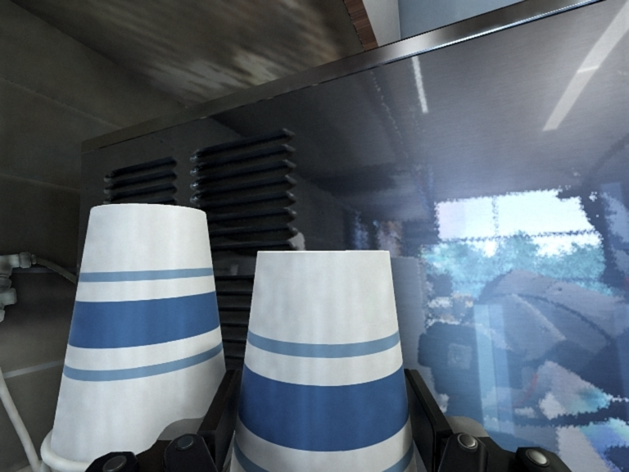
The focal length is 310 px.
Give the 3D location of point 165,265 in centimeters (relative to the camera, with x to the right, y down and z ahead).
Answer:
(-7.3, 1.4, 15.3)

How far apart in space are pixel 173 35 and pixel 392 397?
474 millimetres

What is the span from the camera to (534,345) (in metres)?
0.16

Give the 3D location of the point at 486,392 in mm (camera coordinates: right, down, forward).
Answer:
(90, 81, 164)

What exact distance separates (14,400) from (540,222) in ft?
1.59

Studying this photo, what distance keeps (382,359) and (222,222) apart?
0.17 metres

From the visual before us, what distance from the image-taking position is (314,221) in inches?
8.40

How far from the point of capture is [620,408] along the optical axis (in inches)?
5.60

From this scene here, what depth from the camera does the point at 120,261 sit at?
0.15m

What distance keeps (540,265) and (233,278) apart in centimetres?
19.6

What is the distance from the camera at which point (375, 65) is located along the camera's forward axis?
20.4 cm

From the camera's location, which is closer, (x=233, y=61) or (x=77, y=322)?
(x=77, y=322)

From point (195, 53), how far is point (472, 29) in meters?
0.38

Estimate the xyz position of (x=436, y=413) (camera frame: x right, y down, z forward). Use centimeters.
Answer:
(4.4, 6.4, 11.4)

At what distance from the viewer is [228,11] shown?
0.37m

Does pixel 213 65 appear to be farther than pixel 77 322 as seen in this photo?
Yes

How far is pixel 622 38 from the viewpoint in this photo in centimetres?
15.4

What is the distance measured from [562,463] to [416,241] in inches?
4.48

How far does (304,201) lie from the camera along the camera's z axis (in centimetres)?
21.8

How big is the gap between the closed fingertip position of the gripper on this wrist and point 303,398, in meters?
0.05

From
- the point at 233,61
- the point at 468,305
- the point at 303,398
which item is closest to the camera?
the point at 303,398

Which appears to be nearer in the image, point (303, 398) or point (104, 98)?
point (303, 398)

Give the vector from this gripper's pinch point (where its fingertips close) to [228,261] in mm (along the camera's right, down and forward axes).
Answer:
(-70, -49, 87)

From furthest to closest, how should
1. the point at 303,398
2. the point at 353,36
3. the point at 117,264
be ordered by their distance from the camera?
the point at 353,36 → the point at 117,264 → the point at 303,398

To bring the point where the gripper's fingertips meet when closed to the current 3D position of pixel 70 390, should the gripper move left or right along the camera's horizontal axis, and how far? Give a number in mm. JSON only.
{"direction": "left", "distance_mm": 113}

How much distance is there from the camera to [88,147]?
0.32 meters

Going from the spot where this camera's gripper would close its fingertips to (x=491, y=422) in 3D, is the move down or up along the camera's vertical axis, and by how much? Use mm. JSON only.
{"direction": "down", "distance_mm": 27}
